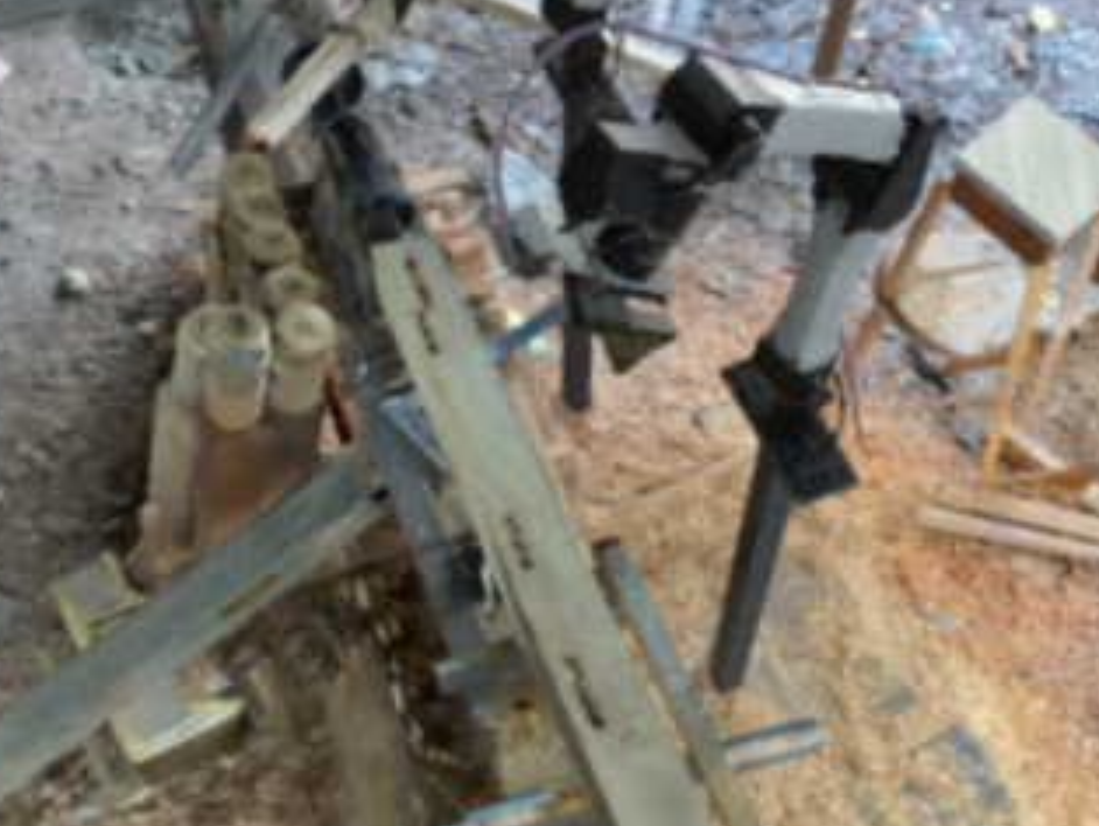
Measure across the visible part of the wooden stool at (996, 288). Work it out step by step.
Real size ≈ 34.3 cm
Edges: (895, 245), (1070, 320)
Apparent size = √((1070 − 895)² + (320 − 245)²) = 190 px
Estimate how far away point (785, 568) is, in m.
2.197
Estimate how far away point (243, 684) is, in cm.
194.7
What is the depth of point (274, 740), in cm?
192.5
